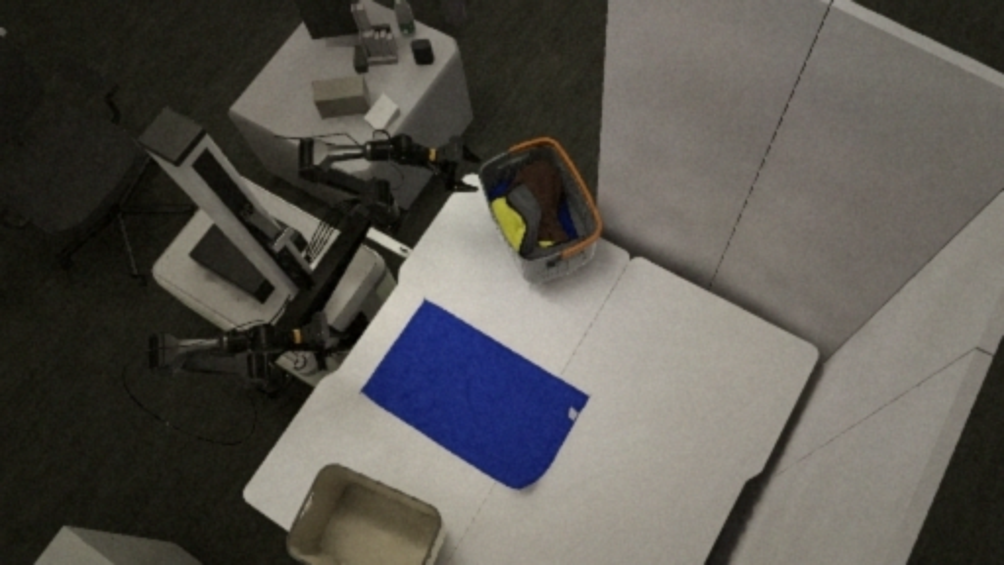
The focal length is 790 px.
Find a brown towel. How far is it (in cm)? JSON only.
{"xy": [553, 232], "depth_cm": 232.6}
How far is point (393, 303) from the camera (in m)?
2.400
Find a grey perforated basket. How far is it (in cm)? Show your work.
Location: (544, 269)
Opposite edges: (510, 147), (571, 270)
Apparent size = √((571 - 510)² + (270 - 147)²) = 137 px
Actual size ≈ 40.9 cm
Depth = focal length × actual size / apparent size = 790 × 40.9 / 137 = 235.8 cm
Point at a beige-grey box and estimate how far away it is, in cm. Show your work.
Location: (350, 89)
Opposite edges: (313, 100), (370, 93)
Apparent size = √((370 - 313)² + (100 - 93)²) = 57 px
Actual size ≈ 20.3 cm
Depth = focal length × actual size / apparent size = 790 × 20.3 / 57 = 281.4 cm
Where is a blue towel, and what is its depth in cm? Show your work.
Location: (516, 420)
Opposite edges: (390, 347), (560, 447)
Apparent size = √((560 - 390)² + (447 - 347)²) = 197 px
Actual size ≈ 58.0 cm
Depth = focal length × actual size / apparent size = 790 × 58.0 / 197 = 232.6 cm
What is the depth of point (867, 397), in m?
1.521
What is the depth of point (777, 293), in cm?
216.8
